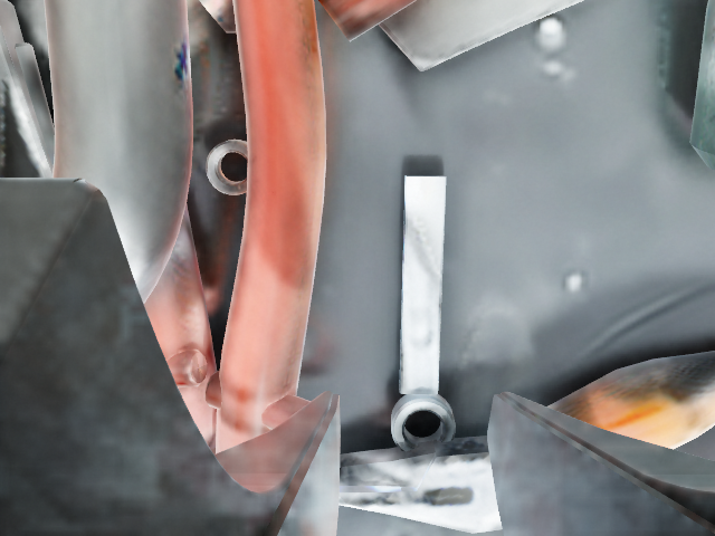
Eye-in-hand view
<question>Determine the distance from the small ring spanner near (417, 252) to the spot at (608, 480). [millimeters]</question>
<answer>about 106mm</answer>
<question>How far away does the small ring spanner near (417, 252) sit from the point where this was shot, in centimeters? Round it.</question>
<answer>about 18cm</answer>
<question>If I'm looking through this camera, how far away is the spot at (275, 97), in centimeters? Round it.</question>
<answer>about 14cm</answer>
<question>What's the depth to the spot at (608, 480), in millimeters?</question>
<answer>about 77mm</answer>
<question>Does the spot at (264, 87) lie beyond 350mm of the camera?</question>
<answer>nope</answer>
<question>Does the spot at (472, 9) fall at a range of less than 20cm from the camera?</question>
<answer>yep</answer>
